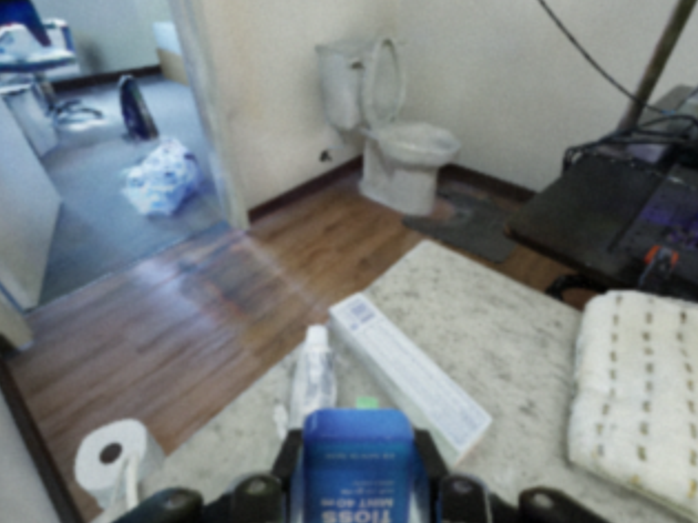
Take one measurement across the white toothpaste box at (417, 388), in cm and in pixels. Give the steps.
Real size ≈ 14.3 cm
Endpoints: (334, 305), (474, 445)
Size in the image = √((474 - 334)² + (445 - 305)²) = 198 px
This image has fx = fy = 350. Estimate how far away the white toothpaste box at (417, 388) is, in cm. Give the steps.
Depth = focal length × real size / size in the image = 350 × 14.3 / 198 = 25.3 cm
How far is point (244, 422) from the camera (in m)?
0.257
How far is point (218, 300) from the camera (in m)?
1.476
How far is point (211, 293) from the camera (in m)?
1.504
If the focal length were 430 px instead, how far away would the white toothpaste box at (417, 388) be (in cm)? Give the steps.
Depth = focal length × real size / size in the image = 430 × 14.3 / 198 = 31.1 cm
